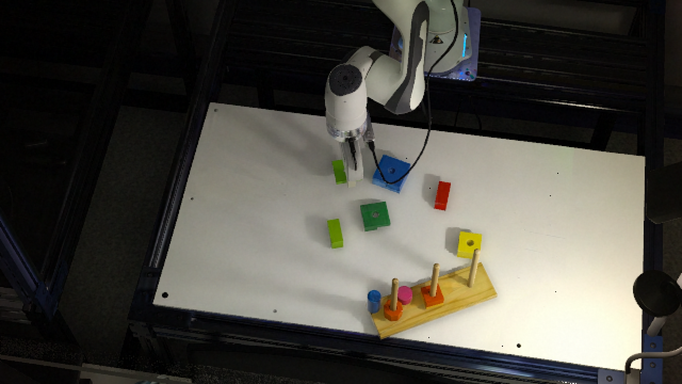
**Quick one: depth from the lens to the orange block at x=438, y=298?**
2.32 m

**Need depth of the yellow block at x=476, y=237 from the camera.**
2.42 m

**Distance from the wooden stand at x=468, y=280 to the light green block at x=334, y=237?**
0.32 m

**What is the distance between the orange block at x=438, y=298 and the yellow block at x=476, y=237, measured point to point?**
0.18 m

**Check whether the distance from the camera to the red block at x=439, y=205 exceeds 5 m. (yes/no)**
no

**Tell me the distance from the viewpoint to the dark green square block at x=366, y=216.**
2.46 m

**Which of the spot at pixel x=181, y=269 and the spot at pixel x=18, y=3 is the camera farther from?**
the spot at pixel x=18, y=3

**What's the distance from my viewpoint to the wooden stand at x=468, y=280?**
2.34 m

